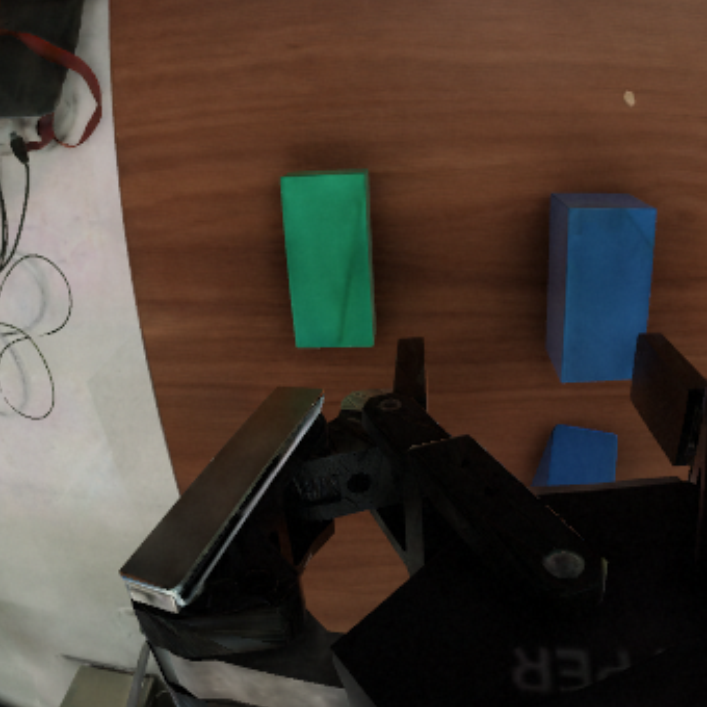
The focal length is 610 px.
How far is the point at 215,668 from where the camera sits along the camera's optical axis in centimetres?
7.5

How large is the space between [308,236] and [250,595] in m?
0.142

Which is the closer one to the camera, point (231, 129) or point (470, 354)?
point (231, 129)

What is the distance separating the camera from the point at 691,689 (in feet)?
0.118

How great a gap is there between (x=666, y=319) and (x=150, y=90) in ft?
0.696

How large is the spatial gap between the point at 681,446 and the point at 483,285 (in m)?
0.103

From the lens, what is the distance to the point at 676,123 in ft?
0.593

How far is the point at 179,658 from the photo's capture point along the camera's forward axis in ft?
0.246

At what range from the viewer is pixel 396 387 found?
13.4cm

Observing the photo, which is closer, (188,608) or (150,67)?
(188,608)

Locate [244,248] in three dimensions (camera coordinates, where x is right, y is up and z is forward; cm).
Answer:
(-4.1, 3.8, 21.9)

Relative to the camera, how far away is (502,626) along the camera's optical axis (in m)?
0.069

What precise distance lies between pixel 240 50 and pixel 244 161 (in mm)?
39

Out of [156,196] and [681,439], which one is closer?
[681,439]

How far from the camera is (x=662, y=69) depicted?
174 mm

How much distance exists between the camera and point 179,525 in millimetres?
83

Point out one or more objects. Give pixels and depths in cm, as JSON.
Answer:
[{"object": "blue block", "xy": [593, 256], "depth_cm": 17.6}, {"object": "rucksack", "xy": [21, 1], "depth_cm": 75.5}, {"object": "green block", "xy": [317, 298], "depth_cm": 20.7}]

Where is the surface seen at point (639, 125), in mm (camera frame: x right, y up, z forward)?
(98, 79, 183)
